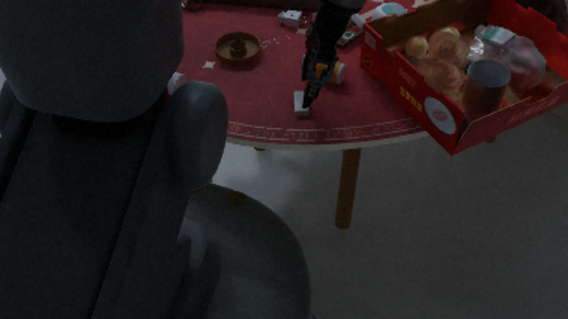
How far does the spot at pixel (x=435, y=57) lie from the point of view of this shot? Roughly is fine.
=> 102 cm
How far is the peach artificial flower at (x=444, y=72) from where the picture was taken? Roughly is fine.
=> 99 cm
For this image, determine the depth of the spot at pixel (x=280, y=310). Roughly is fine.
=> 97 cm
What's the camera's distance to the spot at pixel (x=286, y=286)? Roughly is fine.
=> 99 cm
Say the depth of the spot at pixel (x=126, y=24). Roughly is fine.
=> 61 cm
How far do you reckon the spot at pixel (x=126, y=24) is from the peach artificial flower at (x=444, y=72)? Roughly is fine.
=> 56 cm
